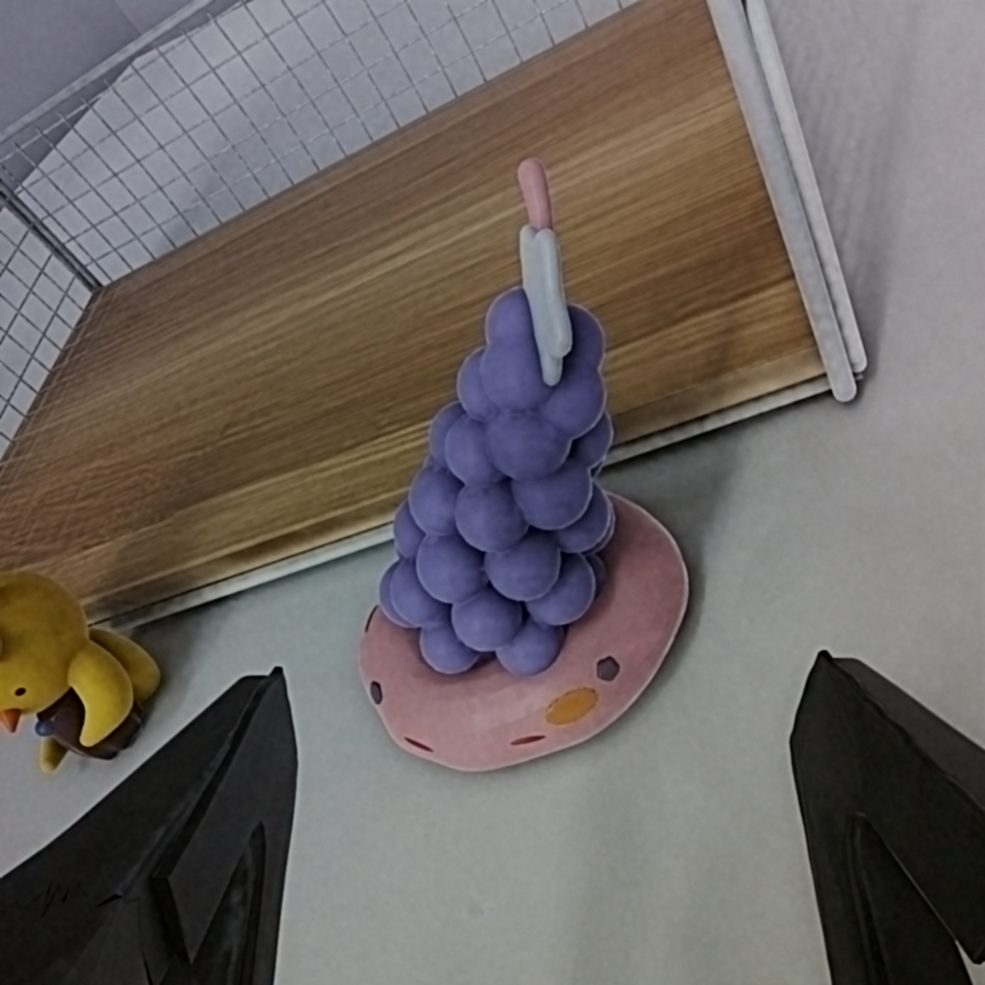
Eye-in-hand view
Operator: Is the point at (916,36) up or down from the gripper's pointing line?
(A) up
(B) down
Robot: A
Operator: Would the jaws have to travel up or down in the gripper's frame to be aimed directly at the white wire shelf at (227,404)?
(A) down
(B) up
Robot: A
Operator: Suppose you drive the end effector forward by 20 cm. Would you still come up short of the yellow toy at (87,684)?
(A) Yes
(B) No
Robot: B
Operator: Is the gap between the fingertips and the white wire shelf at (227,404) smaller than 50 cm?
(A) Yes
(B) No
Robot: A
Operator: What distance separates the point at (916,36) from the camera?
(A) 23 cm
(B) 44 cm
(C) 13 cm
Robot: A
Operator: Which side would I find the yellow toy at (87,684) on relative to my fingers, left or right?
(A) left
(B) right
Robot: A
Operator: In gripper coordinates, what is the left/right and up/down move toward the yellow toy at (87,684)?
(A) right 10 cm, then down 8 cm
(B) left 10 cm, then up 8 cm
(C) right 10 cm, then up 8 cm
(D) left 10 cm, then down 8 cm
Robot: D
